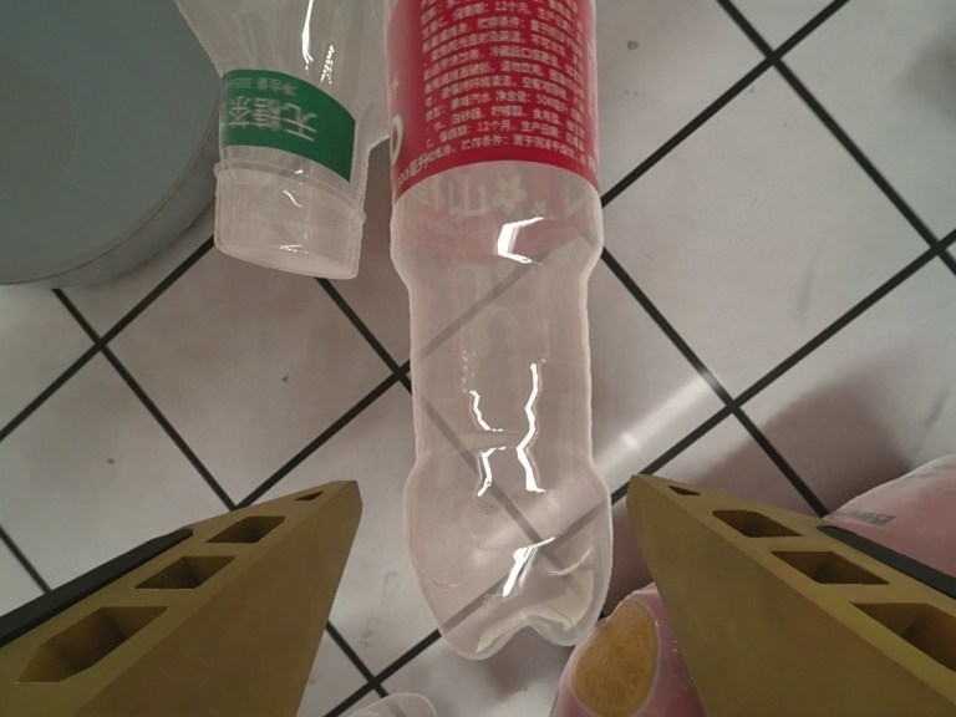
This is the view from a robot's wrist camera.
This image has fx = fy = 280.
Q1. Which direction along each gripper axis, and how far, to get the fingertips on the spot at (905, 398)?
A1. 16.9 cm right; 1.4 cm up; 3.5 cm forward.

Q2. how much distance between gripper fingers and the spot at (625, 21)
A2. Roughly 19.1 cm.

Q3. my fingertips and the spot at (339, 600), less than 20 cm apart? Answer yes or no.
A3. Yes.

